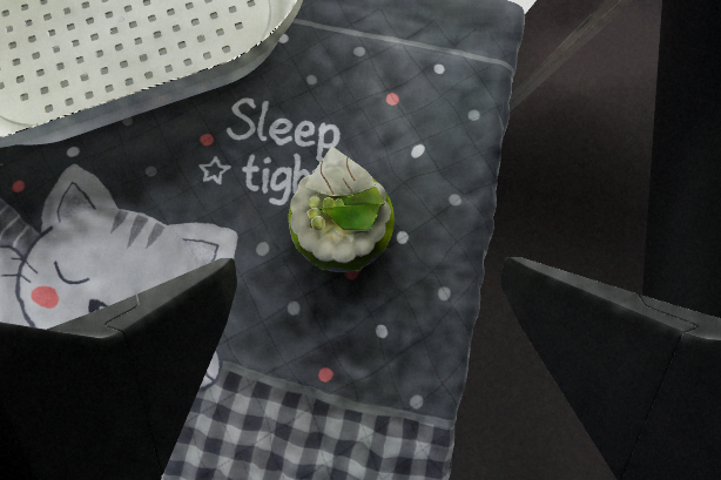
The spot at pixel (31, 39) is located 0.34 m from the end effector's fingertips.
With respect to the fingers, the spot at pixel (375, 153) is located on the right.
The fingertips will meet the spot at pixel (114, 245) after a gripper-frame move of 0.17 m left, 0.05 m down and 0.12 m forward.
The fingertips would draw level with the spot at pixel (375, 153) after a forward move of 0.16 m.
